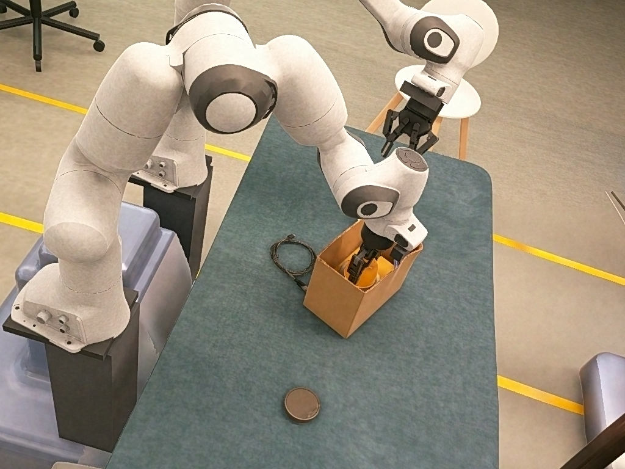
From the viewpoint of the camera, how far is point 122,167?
2.997 feet

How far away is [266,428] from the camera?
1168 millimetres

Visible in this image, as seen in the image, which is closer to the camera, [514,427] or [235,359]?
[235,359]

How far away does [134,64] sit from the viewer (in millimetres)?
820

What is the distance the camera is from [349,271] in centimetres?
130.9

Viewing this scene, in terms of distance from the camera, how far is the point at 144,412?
1.138m

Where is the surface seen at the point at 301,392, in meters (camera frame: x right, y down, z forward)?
(-0.023, 0.315, 1.223)

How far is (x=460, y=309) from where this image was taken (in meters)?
1.493

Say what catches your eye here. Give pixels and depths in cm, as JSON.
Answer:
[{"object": "cardboard box", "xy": [346, 301], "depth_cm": 129.5}, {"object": "cable", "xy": [273, 254], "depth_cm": 146.8}]

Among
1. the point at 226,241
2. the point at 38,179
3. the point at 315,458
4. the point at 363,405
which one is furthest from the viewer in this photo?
the point at 38,179

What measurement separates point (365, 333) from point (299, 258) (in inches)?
9.87

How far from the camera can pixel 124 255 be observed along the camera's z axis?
1.347 m

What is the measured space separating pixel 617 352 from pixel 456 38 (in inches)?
71.96

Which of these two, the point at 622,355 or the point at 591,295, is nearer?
the point at 622,355

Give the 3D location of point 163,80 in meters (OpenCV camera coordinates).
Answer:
(-0.202, -0.209, 0.830)

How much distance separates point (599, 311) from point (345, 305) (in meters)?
1.850

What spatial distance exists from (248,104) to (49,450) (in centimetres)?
112.0

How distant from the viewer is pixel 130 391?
148.8cm
